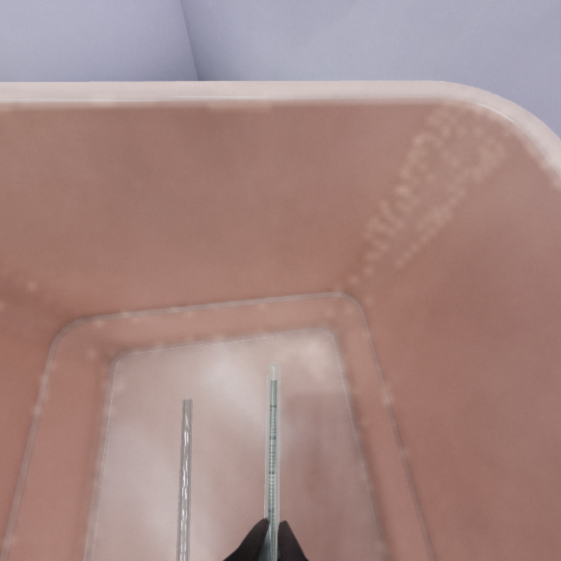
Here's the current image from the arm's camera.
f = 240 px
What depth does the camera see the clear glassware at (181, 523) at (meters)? 0.114
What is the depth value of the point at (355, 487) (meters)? 0.134
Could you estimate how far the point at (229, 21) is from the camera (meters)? 0.288
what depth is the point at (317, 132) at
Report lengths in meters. 0.075
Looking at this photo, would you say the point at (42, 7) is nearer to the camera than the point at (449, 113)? no
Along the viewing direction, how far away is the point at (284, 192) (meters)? 0.090
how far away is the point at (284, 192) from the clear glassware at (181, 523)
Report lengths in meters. 0.170
